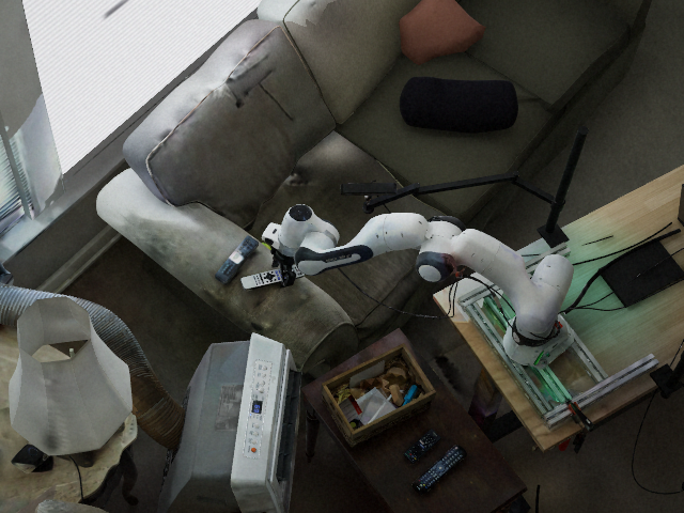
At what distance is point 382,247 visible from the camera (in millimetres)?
4004

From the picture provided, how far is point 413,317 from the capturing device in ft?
16.907

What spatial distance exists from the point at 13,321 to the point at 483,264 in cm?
151.3

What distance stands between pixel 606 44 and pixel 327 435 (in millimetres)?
1860

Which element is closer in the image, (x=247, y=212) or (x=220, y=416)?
(x=220, y=416)

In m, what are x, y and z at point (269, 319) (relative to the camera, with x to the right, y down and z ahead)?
(-0.228, 0.198, 4.342)

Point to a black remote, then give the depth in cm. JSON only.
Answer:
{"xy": [425, 442], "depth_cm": 427.2}

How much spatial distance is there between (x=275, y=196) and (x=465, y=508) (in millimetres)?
1346

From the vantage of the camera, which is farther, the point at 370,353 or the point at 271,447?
the point at 370,353

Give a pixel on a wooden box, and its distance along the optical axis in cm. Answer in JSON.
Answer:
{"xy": [388, 421], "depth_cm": 423.8}

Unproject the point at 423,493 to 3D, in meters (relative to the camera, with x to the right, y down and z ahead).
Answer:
(0.249, 0.722, 4.186)

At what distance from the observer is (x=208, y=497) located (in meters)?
4.111

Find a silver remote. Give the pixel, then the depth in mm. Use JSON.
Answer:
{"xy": [249, 282], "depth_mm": 4361}

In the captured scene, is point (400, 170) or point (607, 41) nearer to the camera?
point (400, 170)

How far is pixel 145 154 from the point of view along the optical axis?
439.4 centimetres

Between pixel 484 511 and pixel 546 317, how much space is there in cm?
69.5

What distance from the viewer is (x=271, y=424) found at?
4030 millimetres

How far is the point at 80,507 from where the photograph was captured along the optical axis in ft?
12.146

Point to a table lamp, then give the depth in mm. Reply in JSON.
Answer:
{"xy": [67, 423], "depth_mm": 3710}

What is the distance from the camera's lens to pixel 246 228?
4.746 m

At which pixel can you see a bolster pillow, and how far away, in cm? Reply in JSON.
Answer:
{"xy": [494, 107], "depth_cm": 493.1}

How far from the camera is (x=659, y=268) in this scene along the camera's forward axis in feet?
14.644
